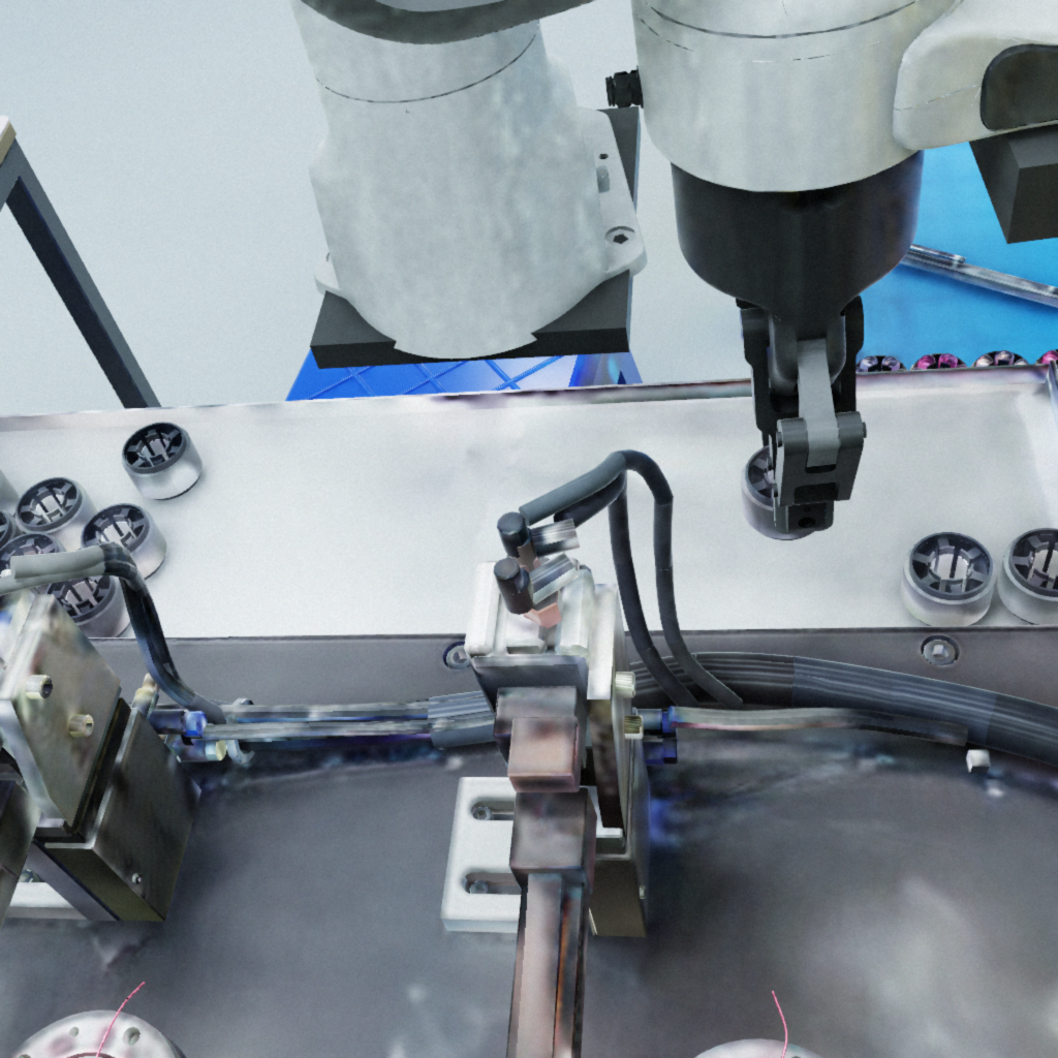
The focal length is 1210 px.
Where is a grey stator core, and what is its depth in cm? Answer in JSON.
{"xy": [934, 564], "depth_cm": 50.0}
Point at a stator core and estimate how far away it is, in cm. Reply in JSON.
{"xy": [161, 445], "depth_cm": 61.9}
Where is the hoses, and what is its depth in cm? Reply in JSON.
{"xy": [595, 479], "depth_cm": 33.7}
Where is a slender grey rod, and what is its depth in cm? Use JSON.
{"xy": [1030, 289], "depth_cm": 77.1}
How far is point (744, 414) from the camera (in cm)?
59.2
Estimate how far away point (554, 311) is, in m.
0.633
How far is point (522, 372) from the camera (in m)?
1.160
